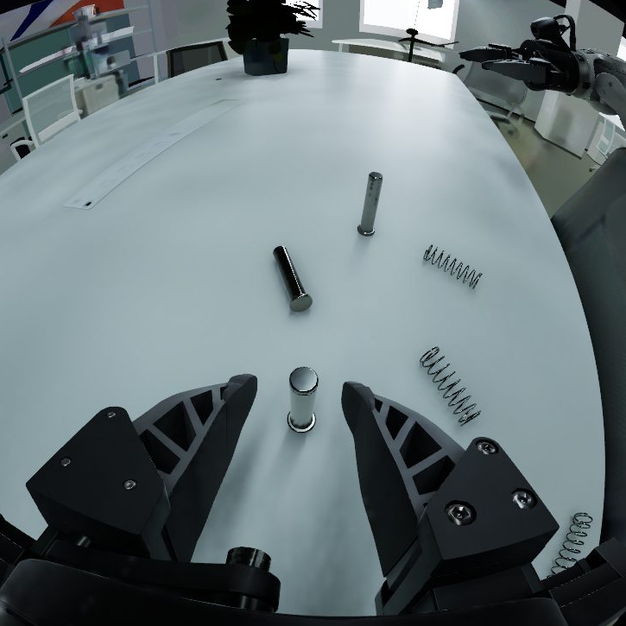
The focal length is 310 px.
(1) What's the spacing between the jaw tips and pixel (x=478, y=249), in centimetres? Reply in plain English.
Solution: From the fingertips, the distance to pixel (x=478, y=249) comes to 24.3 centimeters.
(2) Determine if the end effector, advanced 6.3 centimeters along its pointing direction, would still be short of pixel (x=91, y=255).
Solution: Yes.
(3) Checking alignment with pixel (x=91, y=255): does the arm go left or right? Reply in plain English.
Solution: The side of the gripper that pixel (x=91, y=255) is on is the left.
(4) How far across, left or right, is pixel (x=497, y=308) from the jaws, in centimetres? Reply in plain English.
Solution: With respect to the gripper tips, the lateral displacement of pixel (x=497, y=308) is 15.8 centimeters right.
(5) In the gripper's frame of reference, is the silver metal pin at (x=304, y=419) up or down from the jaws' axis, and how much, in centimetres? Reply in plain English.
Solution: The end-effector-frame vertical offset from the gripper line to the silver metal pin at (x=304, y=419) comes out to 2.5 centimeters down.
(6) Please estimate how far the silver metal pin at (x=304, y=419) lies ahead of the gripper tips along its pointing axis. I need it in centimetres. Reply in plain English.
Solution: The forward offset of the silver metal pin at (x=304, y=419) from the gripper's fingertips along the approach axis is 2.0 centimeters.
